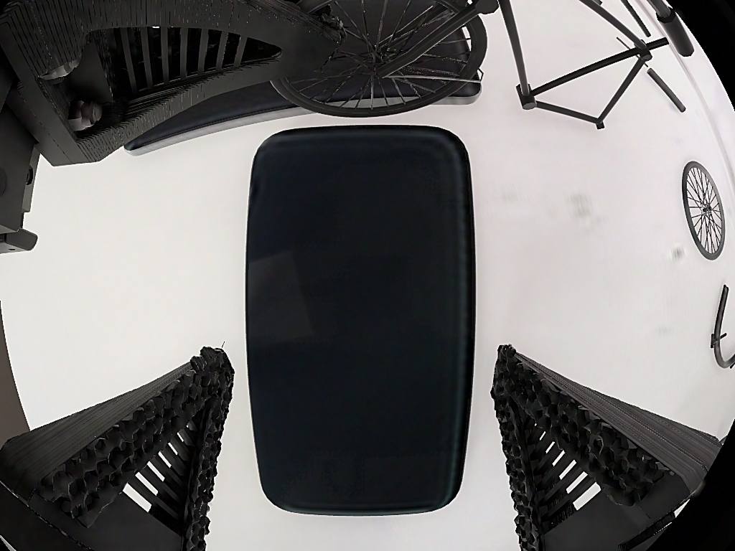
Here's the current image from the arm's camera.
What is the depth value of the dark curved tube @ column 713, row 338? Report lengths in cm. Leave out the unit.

11.1

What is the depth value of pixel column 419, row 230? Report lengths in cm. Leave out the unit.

10.3

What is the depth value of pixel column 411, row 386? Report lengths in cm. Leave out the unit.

10.1

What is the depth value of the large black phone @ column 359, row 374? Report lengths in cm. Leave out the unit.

10.0

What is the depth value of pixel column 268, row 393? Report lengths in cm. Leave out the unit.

10.0

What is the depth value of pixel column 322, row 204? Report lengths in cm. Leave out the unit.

10.2

